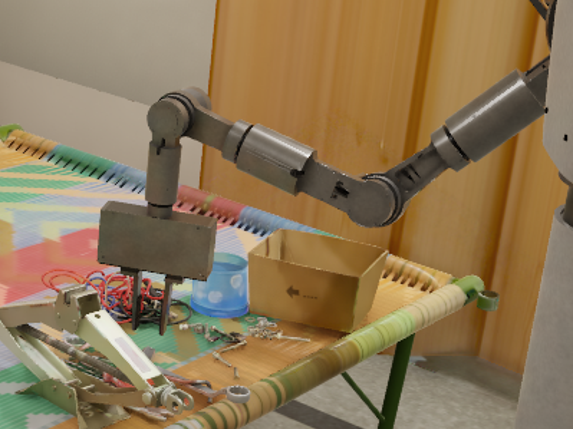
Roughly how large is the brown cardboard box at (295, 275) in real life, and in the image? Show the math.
Real size ≈ 21.7 cm
Endpoints: (248, 266), (375, 291)
Size in pixels = √((375 - 248)² + (291 - 266)²) = 129 px
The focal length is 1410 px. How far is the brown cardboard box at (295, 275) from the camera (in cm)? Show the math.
Depth = focal length × real size / size in pixels = 1410 × 21.7 / 129 = 237.2 cm
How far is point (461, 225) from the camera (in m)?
3.21
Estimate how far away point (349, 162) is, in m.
3.21
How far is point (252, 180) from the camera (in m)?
3.39
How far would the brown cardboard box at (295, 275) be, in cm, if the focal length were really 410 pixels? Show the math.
Depth = focal length × real size / size in pixels = 410 × 21.7 / 129 = 69.0 cm
